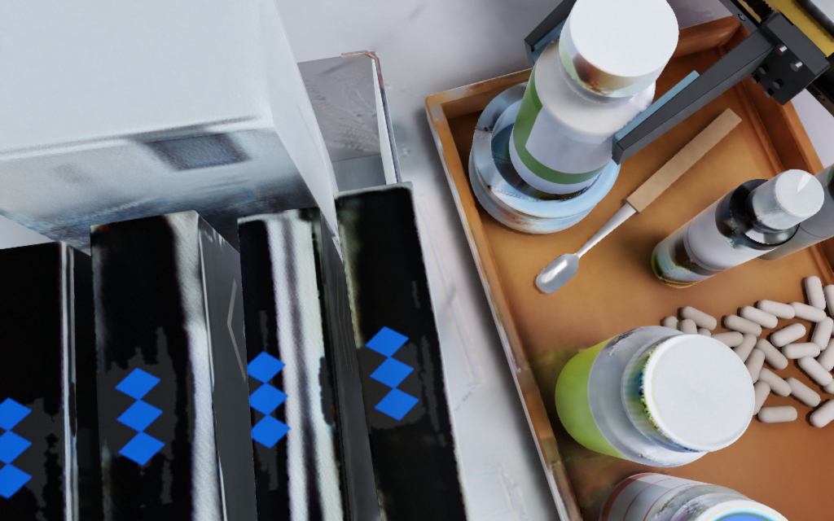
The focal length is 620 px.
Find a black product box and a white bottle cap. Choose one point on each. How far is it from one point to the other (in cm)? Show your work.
Black product box: pixel (393, 256), depth ≈ 16.8 cm
White bottle cap: pixel (619, 59), depth ≈ 21.2 cm
Gap across the image ≈ 10.1 cm
Depth gap = 21.2 - 16.8 = 4.4 cm
Straight-line distance = √(gap across the image² + depth gap²) = √(10.1² + 4.4²) = 11.0 cm
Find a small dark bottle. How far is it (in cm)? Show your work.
Location: (727, 226)
Edge pixels: (702, 210), (738, 264)
Apparent size = √((738 - 702)² + (264 - 210)²) = 65 px
Physical size ≈ 2.8 cm
Depth = focal length · physical size / apparent size = 620 · 2.8 / 65 = 26.7 cm
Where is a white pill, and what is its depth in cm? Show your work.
Location: (817, 293)
Edge pixels: (811, 276), (818, 309)
Apparent size = √((818 - 811)² + (309 - 276)²) = 34 px
Physical size ≈ 1.8 cm
Depth = focal length · physical size / apparent size = 620 · 1.8 / 34 = 32.8 cm
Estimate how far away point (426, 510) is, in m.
0.152
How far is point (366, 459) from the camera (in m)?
0.227
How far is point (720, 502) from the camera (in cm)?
22.0
